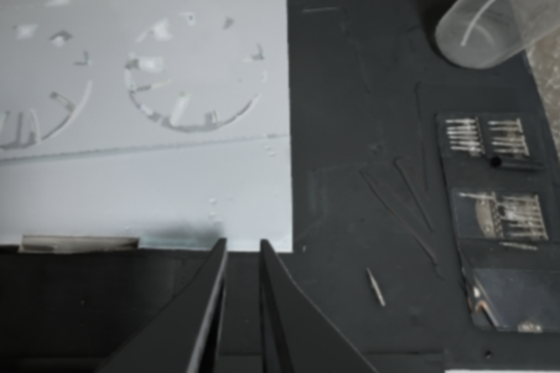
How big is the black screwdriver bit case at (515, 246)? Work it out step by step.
Actual size: about 20.1 cm
Endpoints: (489, 112), (532, 331)
Size in the image = sqrt((532 - 489)^2 + (331 - 112)^2) = 223 px
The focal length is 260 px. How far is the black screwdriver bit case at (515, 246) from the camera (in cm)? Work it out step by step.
Distance = focal length * actual size / size in the image = 260 * 20.1 / 223 = 23.4 cm
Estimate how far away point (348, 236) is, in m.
0.237
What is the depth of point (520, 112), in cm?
27.4
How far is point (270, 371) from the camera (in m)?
0.080
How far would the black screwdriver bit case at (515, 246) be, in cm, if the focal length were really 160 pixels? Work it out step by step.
Distance = focal length * actual size / size in the image = 160 * 20.1 / 223 = 14.4 cm
